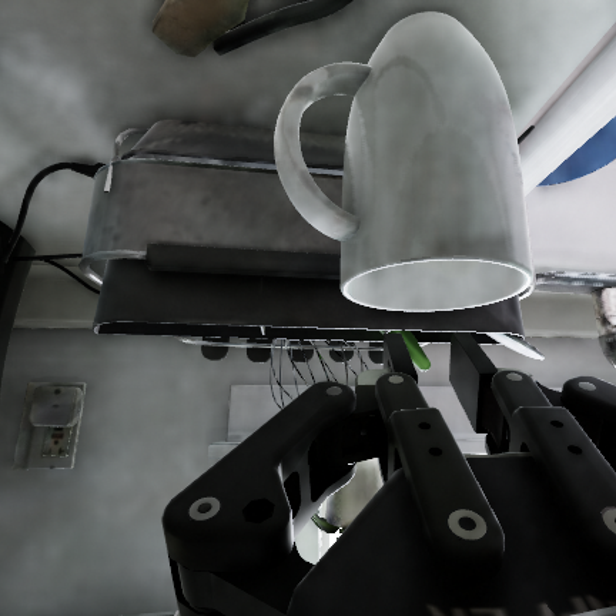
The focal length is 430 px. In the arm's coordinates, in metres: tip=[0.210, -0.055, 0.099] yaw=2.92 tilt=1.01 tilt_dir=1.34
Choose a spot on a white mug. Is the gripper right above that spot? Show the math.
White mug: pixel (414, 188)
Where the gripper would land: (414, 95)
Error right in the image: about -0.003 m
Error up in the image: about 0.005 m (measured parallel to the ground, though from here the point appears below the landing spot)
Image right, in the arm's axes = (cos(yaw), sin(yaw)) = (cos(2.92), sin(2.92)) = (-0.976, 0.220)
Image up, in the arm's axes = (-sin(yaw), cos(yaw)) = (-0.220, -0.976)
Move = error right * image right + error up * image up = -0.003 * (-0.976, 0.220) + 0.005 * (-0.220, -0.976) = (0.002, -0.006) m
New position = tip + move = (0.210, -0.055) + (0.002, -0.006) = (0.212, -0.061) m
Length of the move = sqrt(0.002^2 + (-0.006)^2) = 0.006 m
Lined up (within 0.02 m)? 0.006 < 0.02, so yes
